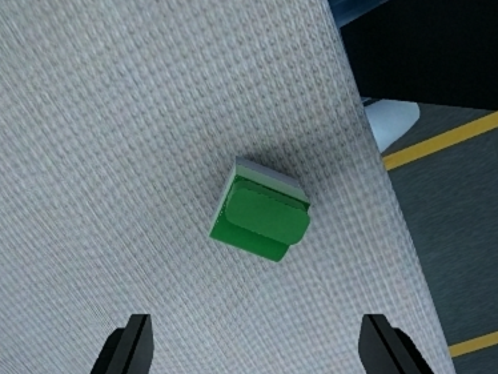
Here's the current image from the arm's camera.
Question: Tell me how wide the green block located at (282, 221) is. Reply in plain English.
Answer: roughly 73 millimeters

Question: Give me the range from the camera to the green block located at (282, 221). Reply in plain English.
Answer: It's roughly 249 millimeters from the lens.

